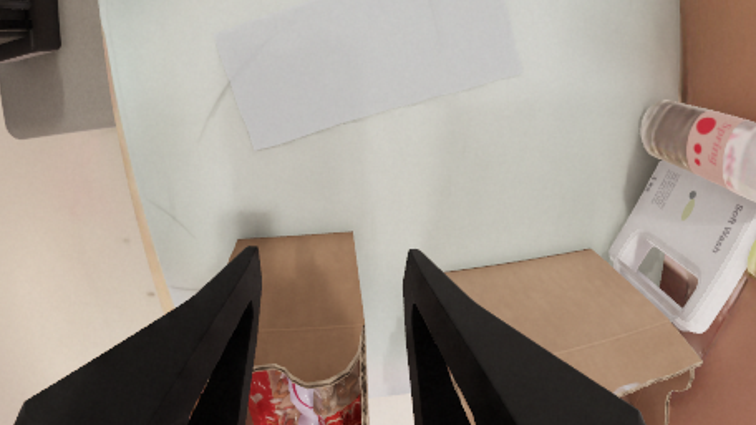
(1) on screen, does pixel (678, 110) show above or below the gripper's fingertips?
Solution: above
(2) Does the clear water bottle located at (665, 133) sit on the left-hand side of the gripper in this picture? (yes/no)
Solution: no
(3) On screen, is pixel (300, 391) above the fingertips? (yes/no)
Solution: no
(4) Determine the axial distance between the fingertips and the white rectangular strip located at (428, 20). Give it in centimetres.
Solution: ~26.9 cm
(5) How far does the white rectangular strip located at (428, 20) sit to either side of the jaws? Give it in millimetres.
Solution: right by 78 mm
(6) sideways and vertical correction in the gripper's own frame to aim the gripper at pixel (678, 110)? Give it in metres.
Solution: right by 0.327 m, down by 0.027 m
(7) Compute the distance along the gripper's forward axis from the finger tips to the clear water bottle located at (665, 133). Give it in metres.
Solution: ~0.213 m
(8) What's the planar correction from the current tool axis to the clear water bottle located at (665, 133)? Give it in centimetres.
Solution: right by 31.4 cm, down by 5.1 cm
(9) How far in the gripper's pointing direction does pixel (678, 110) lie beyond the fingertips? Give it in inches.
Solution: ~8.5 in
